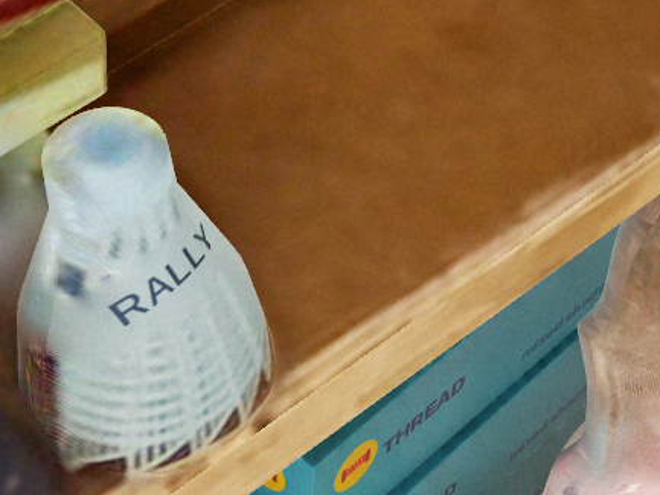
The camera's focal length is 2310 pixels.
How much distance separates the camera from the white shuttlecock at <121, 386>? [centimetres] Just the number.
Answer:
41.4
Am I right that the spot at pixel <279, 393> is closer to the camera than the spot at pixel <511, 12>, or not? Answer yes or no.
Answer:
yes
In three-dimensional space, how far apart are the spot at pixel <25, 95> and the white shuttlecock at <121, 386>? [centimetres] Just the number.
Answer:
5.8
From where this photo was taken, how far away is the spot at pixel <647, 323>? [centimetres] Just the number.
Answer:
67.5
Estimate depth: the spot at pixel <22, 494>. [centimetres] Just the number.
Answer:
42.5
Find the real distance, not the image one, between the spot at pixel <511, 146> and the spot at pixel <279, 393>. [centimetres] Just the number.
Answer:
8.0
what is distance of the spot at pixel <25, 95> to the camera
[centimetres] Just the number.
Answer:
42.7
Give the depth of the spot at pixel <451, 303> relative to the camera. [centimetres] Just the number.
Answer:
46.3
